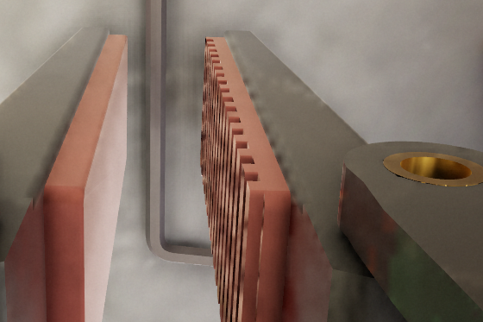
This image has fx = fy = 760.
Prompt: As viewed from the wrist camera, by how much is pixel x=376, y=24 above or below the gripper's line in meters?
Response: 0.010 up

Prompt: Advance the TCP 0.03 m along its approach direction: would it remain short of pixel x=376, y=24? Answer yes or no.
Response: no

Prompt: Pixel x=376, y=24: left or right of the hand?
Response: right

